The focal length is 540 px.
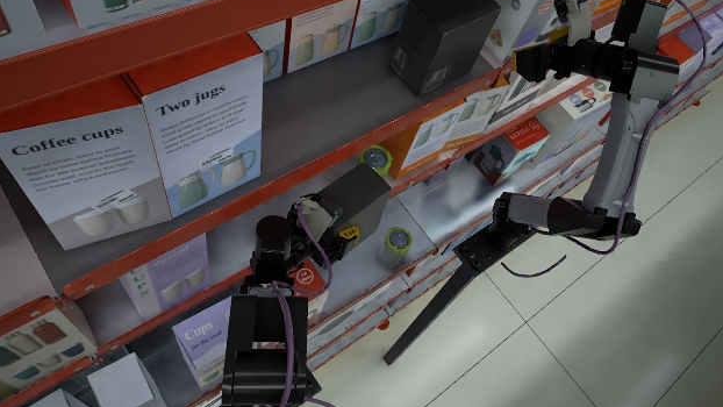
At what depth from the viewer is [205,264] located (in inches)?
38.46

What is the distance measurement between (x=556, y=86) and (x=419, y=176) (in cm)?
57.4

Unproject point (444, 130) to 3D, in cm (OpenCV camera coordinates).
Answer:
(18.8, -16.4, 120.1)

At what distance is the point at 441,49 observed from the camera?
0.894 meters

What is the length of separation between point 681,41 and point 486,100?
1.327m

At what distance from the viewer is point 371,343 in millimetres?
2194

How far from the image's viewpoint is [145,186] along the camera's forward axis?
0.695 metres

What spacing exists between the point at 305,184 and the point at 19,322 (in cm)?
63.6

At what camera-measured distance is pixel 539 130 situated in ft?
5.336

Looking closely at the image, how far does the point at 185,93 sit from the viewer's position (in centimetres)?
59.7

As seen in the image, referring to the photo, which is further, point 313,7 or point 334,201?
point 334,201

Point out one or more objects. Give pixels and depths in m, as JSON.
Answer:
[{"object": "black box", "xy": [435, 38], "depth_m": 0.879}]

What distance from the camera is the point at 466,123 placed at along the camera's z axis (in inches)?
49.59

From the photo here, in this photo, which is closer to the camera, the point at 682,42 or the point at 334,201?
the point at 334,201

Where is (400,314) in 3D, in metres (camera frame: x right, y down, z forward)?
(0.167, 0.470, 2.276)

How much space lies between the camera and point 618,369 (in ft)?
7.639

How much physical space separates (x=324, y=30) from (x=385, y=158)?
319mm

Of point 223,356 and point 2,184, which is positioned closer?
point 2,184
